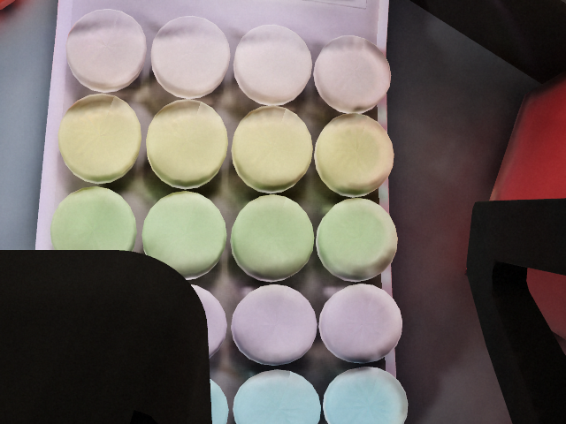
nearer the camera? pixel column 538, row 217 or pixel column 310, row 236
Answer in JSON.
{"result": "pixel column 538, row 217"}
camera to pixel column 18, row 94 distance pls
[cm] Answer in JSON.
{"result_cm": 17.5}
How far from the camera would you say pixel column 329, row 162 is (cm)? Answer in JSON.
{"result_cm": 16.0}
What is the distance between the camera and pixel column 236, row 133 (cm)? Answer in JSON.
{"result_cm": 15.8}
